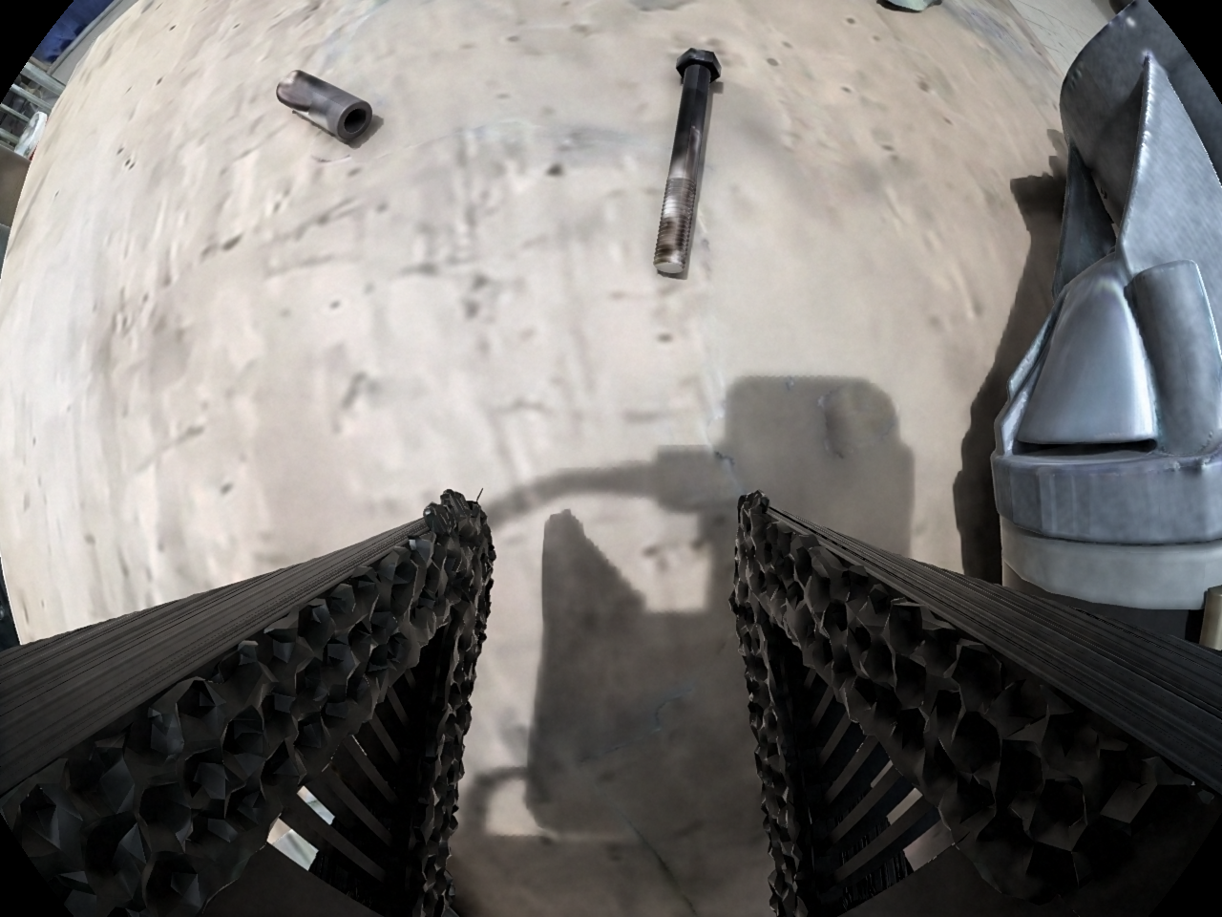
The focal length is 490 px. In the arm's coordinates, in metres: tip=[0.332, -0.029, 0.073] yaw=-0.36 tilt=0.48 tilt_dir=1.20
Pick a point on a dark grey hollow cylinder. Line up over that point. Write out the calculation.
Dark grey hollow cylinder: at (316, 97)
Spot straight below the gripper: (609, 515)
Offset right in the picture ≈ -0.089 m
Offset up in the picture ≈ 0.123 m
Picture right, in the arm's axes = (cos(yaw), sin(yaw)) = (cos(-0.36), sin(-0.36)) = (0.936, -0.352)
Picture up, in the arm's axes = (-sin(yaw), cos(yaw)) = (0.352, 0.936)
Move = offset right × picture right + offset up × picture up = -0.089 × (0.936, -0.352) + 0.123 × (0.352, 0.936) = (-0.040, 0.146) m
Goal = tip + move = (0.332, -0.029) + (-0.040, 0.146) = (0.292, 0.117) m
Length of the move = √((-0.040)² + 0.146²) = 0.151 m
Lined up before the move (within 0.02 m)? 0.151 ≥ 0.02, so no
